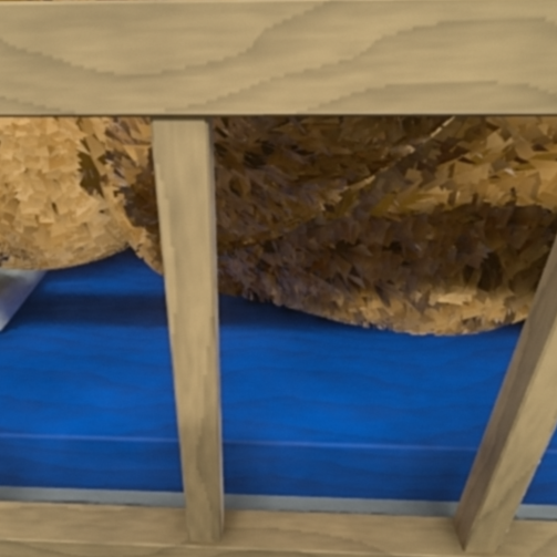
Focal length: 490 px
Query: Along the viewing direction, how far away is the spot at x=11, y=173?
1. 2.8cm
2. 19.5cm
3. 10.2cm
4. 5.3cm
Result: 3
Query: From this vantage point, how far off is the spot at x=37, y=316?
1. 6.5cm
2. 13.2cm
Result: 2
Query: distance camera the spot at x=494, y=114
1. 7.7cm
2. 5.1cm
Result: 2
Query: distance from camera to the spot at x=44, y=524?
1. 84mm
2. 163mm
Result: 1
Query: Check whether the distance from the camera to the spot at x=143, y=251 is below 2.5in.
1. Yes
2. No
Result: 2
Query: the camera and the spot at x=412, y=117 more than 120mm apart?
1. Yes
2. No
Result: 2
